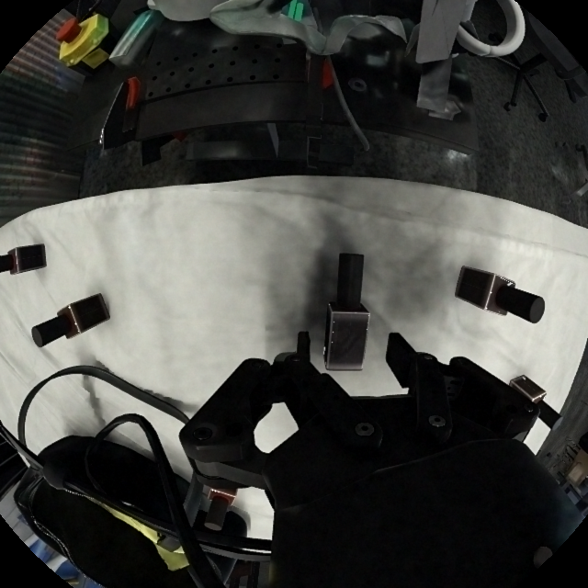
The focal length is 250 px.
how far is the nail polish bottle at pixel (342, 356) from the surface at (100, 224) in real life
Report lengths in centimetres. 22.4
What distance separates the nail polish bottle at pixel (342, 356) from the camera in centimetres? 16.6
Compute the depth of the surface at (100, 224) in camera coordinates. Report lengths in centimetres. 16.8
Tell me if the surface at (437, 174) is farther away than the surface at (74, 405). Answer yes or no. Yes
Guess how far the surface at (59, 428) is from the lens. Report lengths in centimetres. 25.0
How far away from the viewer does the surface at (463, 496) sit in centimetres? 2.3
